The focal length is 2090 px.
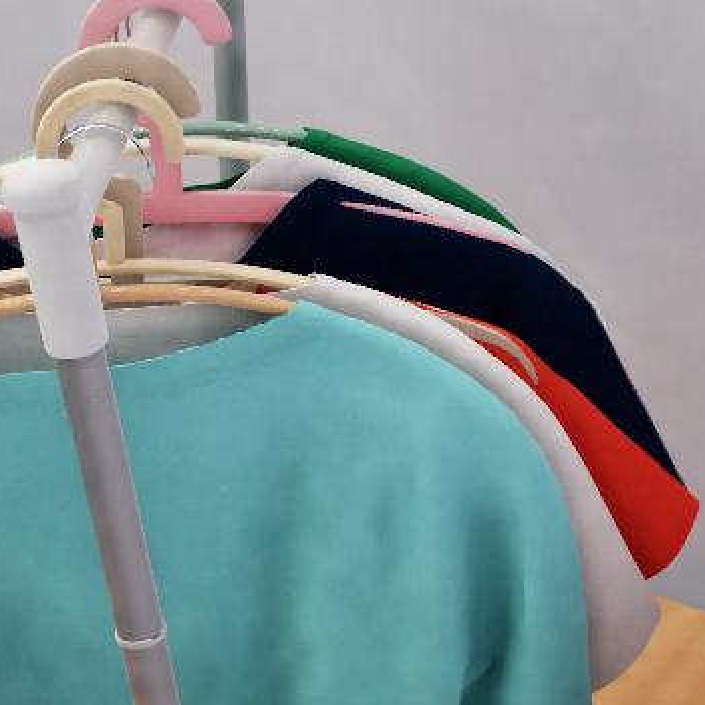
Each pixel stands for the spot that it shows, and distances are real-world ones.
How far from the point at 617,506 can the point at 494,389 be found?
12.9 cm

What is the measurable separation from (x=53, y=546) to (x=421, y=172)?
29.6 centimetres

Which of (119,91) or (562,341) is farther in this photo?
(562,341)

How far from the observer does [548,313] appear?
1127mm

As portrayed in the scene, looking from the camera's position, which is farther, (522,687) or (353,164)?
(353,164)

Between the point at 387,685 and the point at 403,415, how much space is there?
0.140m

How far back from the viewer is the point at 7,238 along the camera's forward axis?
1100 millimetres

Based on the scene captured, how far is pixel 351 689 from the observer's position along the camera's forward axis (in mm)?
1021

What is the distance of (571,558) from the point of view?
102.4 centimetres

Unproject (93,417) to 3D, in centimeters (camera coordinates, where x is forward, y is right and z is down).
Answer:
(86.5, -10.7, 2.7)

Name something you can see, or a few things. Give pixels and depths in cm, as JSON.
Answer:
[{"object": "light green hanger", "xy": [214, 129], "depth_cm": 111.3}, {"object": "light yellow hanger", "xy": [111, 224], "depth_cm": 96.1}, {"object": "light orange hanger", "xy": [162, 295], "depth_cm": 95.0}, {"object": "metal clothes rail", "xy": [79, 335], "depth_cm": 84.6}]

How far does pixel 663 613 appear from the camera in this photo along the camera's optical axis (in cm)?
150.7

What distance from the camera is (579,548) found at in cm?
105.7

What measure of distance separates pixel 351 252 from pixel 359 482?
0.566ft

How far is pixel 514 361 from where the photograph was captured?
105.7 cm

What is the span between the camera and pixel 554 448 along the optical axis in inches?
40.75

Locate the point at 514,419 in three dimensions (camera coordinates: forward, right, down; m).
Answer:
(0.997, 0.077, 0.032)
